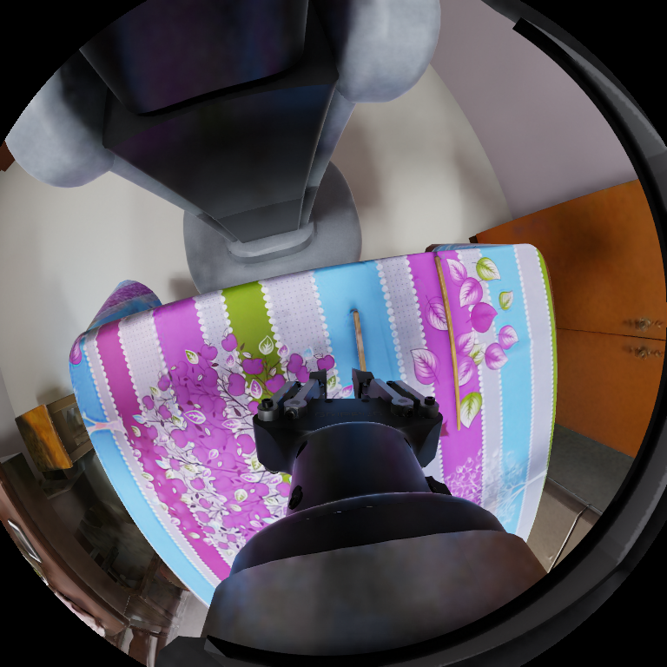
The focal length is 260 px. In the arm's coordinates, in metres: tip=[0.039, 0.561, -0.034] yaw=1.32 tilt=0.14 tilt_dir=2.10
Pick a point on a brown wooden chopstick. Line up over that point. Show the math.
Brown wooden chopstick: at (447, 318)
Where the gripper would land: (330, 359)
Offset right in the picture: about 0.143 m
Offset up in the picture: about 0.049 m
Picture right, in the arm's axes = (cos(yaw), sin(yaw)) = (cos(1.32), sin(1.32)) = (0.248, 0.969)
Picture up, in the arm's axes = (-sin(yaw), cos(yaw)) = (-0.969, 0.248)
Move = offset right * picture right + offset up * picture up = 0.143 * (0.248, 0.969) + 0.049 * (-0.969, 0.248) = (-0.012, 0.151) m
New position = tip + move = (0.039, 0.561) + (-0.012, 0.151) = (0.027, 0.712) m
Length of the move = sqrt((-0.012)^2 + 0.151^2) = 0.151 m
Already lined up (within 0.02 m)? 0.151 >= 0.02, so no
